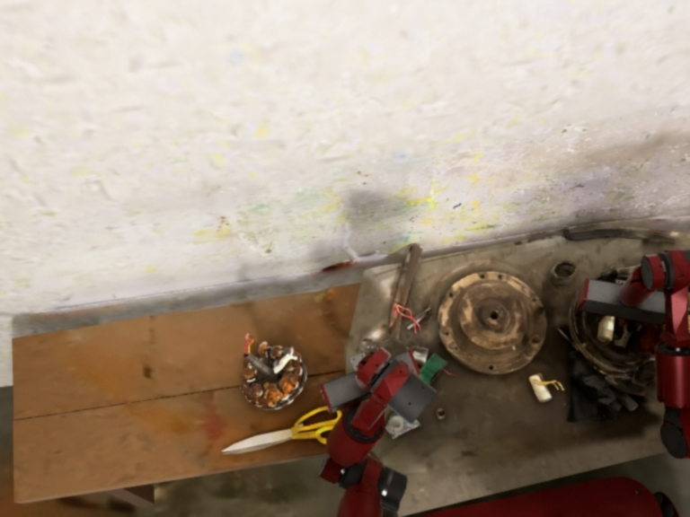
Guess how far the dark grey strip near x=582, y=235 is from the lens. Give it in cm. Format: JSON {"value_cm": 166}
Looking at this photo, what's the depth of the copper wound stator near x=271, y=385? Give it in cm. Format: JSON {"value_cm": 152}
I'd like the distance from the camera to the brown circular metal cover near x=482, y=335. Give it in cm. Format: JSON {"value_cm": 153}
